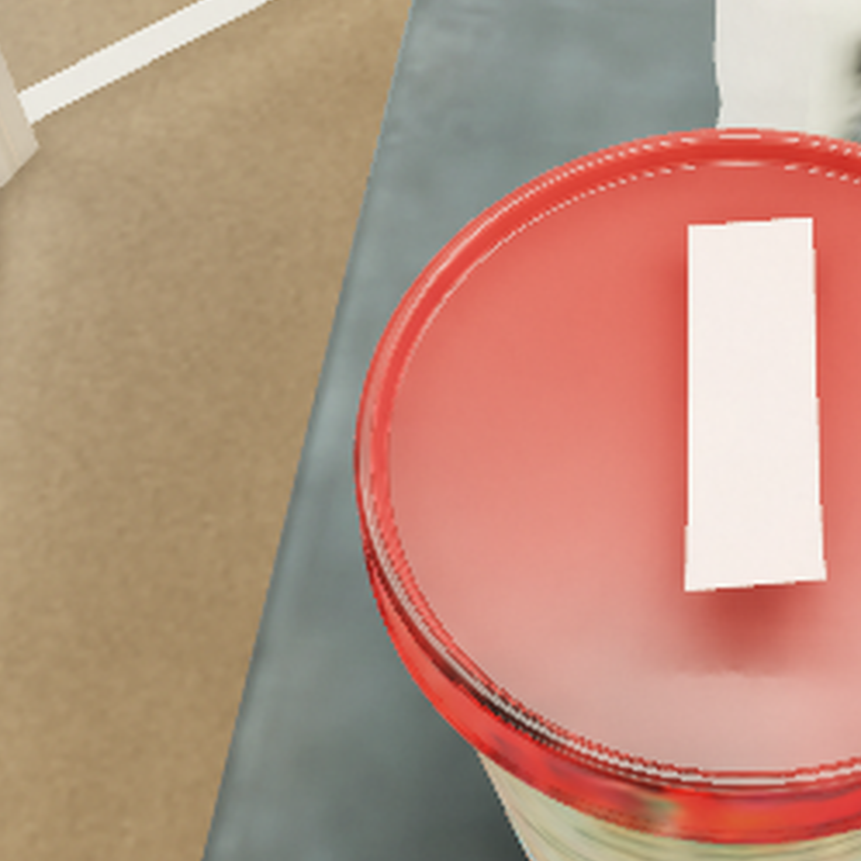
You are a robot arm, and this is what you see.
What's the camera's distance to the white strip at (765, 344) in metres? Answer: roughly 0.323 m
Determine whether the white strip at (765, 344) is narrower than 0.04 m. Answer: yes
